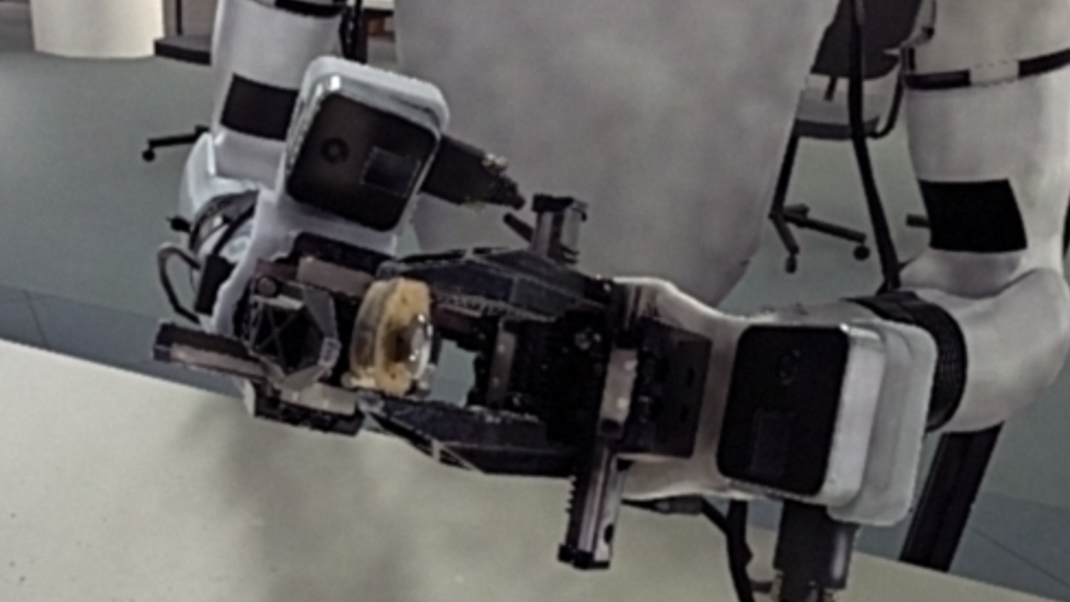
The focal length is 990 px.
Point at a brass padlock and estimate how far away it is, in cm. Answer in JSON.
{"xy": [401, 355], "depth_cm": 20.8}
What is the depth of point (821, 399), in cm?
23.1
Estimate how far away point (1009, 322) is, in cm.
41.7
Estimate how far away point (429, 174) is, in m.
0.34
